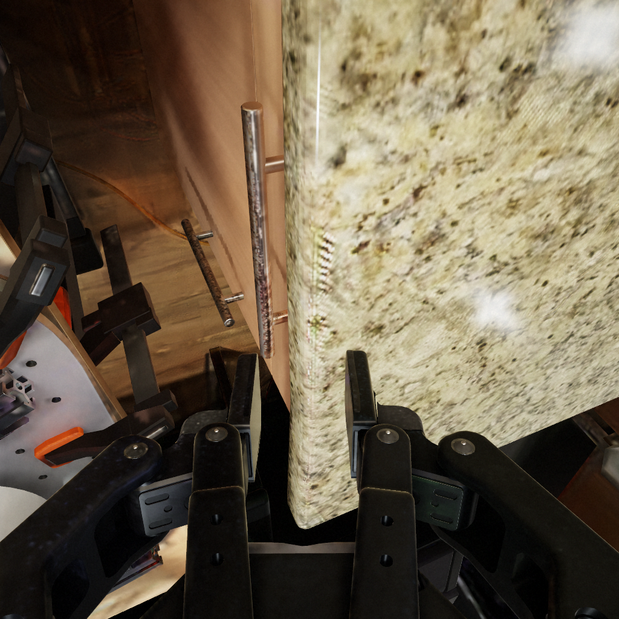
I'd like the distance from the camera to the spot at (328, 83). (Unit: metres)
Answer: 0.194
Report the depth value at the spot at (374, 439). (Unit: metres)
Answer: 0.130
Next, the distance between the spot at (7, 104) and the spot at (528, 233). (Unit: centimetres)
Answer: 38.2
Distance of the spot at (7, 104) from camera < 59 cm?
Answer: yep
